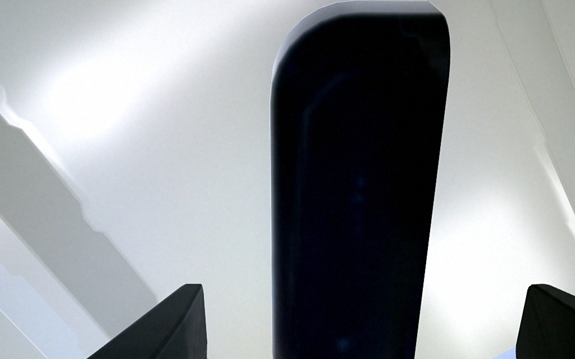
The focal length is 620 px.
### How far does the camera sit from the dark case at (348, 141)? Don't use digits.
One hundred seven millimetres.

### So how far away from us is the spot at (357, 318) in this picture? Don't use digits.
One hundred twenty-four millimetres.

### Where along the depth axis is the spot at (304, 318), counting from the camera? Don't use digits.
One hundred twenty-four millimetres.

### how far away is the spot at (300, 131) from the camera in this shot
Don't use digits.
One hundred seven millimetres.

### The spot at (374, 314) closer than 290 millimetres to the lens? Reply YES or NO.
YES.

